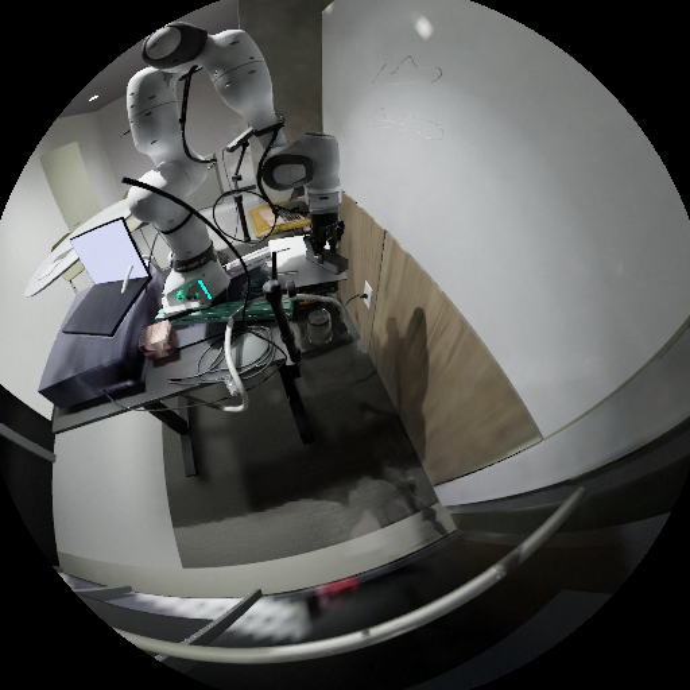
the brownish-pink box @ x=155, y=340 distance to camera (m)	0.52
depth of the laptop @ x=97, y=245 (m)	0.48
distance camera to the metal cup @ x=322, y=322 (m)	0.57
